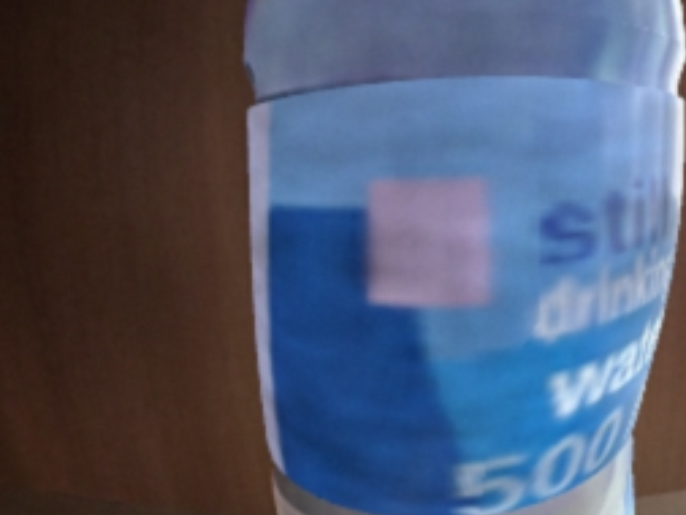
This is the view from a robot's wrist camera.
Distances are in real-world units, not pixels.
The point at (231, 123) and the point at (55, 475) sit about 199 millimeters from each other.
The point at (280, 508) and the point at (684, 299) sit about 181 millimeters from each other.
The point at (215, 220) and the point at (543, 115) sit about 177 millimeters from each other.
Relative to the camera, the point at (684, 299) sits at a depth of 186 millimeters.
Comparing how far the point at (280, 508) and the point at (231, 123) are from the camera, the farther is the point at (231, 123).
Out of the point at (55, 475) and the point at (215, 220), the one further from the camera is the point at (55, 475).
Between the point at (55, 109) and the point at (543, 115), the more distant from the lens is the point at (55, 109).
